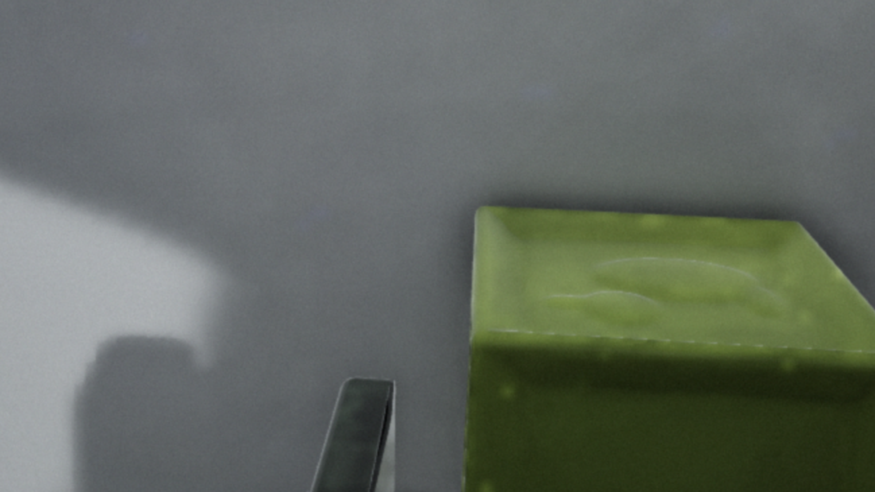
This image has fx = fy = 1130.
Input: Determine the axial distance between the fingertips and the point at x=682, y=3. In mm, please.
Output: Around 27 mm.
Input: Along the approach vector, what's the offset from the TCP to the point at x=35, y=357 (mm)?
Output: Around 26 mm.
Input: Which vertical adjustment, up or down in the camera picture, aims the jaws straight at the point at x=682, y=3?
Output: Up.
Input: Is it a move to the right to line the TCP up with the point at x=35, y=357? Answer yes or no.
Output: No.
